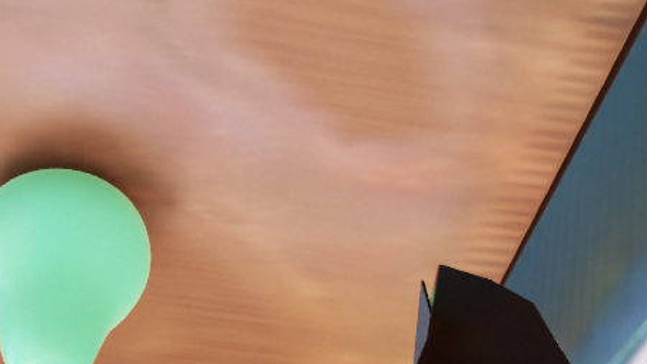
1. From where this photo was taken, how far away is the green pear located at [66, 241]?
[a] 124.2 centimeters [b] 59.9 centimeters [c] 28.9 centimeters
c
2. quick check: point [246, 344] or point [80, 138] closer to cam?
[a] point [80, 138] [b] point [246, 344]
a
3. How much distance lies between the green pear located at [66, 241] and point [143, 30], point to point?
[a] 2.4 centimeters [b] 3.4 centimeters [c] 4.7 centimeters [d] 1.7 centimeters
c
